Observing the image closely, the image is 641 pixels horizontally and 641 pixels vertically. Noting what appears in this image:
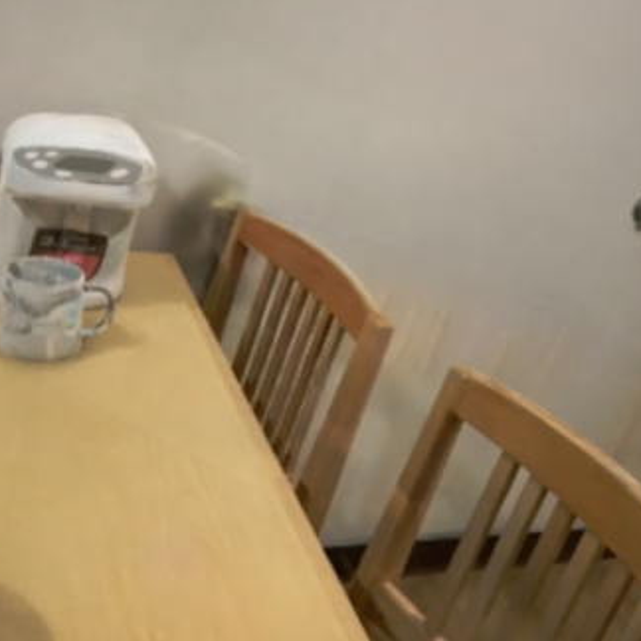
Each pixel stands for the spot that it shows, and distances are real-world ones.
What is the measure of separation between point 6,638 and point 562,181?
1361 millimetres

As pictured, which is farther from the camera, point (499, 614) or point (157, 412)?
point (499, 614)

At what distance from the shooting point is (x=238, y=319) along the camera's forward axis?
155.9cm

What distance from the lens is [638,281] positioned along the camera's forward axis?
186.3cm

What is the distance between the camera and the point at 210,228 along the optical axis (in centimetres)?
145.9

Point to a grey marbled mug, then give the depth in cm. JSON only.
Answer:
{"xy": [34, 325], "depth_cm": 99.0}

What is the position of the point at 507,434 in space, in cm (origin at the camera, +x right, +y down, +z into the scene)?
(21.3, 12.8, 96.3)

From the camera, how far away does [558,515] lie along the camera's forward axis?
2.958 feet

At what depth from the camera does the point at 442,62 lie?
57.80 inches

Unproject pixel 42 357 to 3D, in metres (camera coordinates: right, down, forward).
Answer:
(-0.334, 0.043, 1.007)

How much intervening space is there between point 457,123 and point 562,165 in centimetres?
26.5

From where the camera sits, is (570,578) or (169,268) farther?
(169,268)

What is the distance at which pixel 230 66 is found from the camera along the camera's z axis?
52.91 inches

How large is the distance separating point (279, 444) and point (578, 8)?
0.96 metres

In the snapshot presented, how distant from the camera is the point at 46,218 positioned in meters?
1.09

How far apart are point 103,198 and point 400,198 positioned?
661 millimetres

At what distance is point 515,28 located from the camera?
148.8 cm

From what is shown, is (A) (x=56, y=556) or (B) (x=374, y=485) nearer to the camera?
(A) (x=56, y=556)
